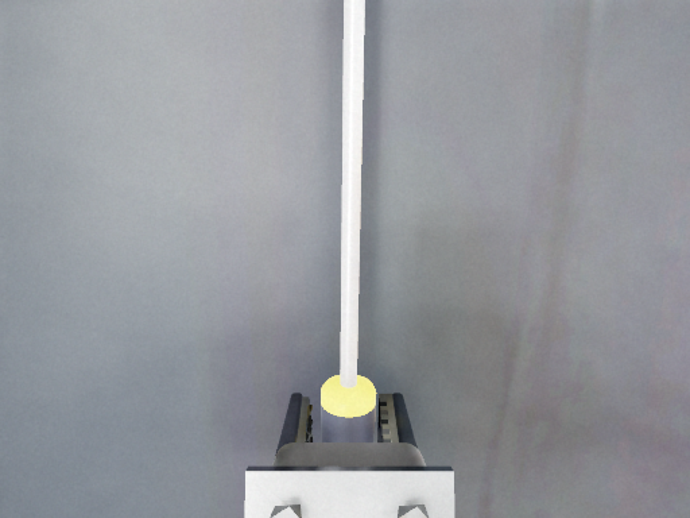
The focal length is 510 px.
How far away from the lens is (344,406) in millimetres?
136

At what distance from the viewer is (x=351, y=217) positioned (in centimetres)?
12.5

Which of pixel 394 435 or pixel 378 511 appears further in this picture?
pixel 394 435

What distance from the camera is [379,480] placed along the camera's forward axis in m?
0.066

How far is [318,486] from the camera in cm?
6.6

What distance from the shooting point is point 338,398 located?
0.449 ft

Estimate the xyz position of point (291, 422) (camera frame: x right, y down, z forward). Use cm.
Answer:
(-1.5, 4.6, 14.2)

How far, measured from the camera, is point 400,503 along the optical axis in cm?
6.6

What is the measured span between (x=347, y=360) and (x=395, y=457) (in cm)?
6.2

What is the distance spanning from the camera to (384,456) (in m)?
0.076

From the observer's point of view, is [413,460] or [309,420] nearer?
[413,460]

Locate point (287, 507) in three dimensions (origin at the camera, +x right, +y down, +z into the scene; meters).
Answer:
(-0.007, 0.031, 0.064)

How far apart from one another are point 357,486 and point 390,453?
0.013 m

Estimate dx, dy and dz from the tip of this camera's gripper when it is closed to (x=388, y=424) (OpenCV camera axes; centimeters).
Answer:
(1.2, -0.6, -1.8)

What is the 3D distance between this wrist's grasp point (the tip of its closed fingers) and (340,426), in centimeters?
2.2

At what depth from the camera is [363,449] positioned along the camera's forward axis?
0.079 m

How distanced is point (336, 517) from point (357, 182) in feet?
0.253

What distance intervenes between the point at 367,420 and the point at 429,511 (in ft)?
0.245

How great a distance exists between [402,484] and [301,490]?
13 mm

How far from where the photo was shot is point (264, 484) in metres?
0.066

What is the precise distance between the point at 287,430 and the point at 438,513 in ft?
0.262

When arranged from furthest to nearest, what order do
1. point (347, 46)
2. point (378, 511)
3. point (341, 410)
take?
point (341, 410)
point (347, 46)
point (378, 511)

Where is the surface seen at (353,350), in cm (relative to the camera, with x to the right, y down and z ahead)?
(0.2, 2.4, 13.7)

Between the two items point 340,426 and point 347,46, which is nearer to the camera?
point 347,46

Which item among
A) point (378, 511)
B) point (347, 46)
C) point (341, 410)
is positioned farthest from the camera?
point (341, 410)
